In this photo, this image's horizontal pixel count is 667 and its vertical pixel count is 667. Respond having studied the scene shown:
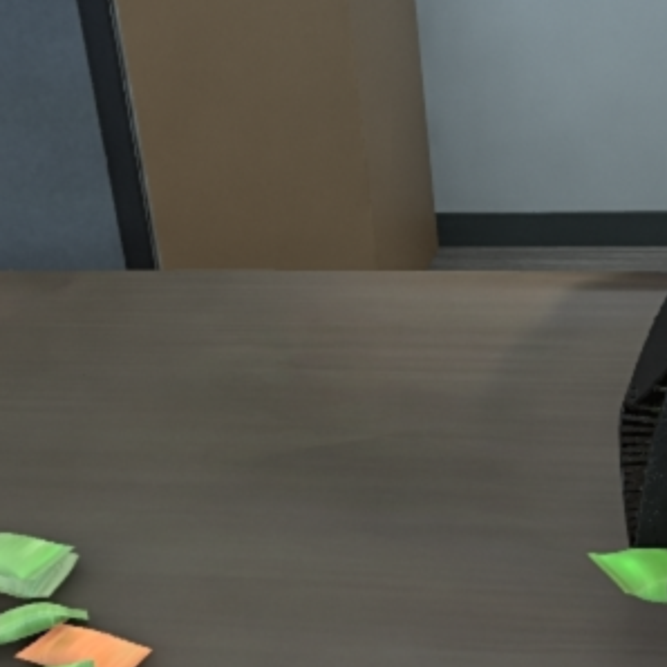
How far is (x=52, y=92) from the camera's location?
3.310 ft

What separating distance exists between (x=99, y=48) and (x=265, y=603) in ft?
1.65

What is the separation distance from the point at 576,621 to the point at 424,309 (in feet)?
1.02

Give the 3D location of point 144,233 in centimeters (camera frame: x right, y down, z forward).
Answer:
(-12.8, -6.8, 105.9)

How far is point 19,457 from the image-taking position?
2.472 ft

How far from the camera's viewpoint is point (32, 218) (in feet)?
3.41

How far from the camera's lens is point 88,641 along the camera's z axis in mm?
586

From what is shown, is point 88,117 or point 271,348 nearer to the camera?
point 271,348

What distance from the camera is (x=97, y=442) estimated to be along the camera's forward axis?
759mm

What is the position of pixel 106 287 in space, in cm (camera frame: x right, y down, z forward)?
(-13.7, -2.8, 94.3)

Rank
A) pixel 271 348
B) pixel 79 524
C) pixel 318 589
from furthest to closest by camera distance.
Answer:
1. pixel 271 348
2. pixel 79 524
3. pixel 318 589

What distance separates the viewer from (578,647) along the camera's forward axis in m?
0.56

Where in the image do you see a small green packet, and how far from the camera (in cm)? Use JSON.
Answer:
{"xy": [636, 571], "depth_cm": 49.0}

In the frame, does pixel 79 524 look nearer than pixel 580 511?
No

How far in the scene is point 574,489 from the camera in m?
0.66

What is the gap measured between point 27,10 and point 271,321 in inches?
10.98

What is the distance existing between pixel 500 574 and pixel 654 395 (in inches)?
5.34

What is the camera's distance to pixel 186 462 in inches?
28.70
